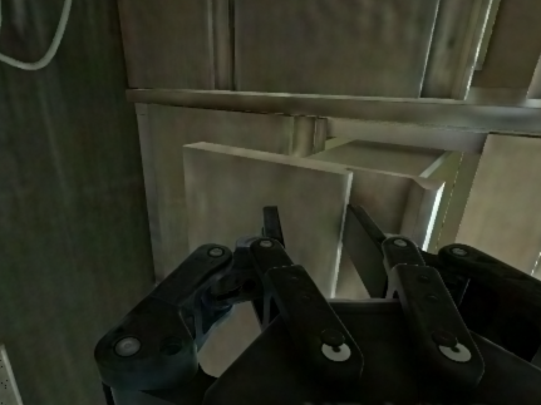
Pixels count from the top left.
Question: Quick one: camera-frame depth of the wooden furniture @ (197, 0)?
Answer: 17.5 inches

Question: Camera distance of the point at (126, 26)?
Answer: 20.8 inches

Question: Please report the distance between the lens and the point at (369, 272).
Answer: 5.4 inches

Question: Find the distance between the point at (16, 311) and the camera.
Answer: 18.6 inches

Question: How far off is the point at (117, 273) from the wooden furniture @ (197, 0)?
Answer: 18.7 inches

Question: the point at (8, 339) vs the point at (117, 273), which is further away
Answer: the point at (117, 273)

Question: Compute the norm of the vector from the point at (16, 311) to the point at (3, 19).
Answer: 15.7 inches

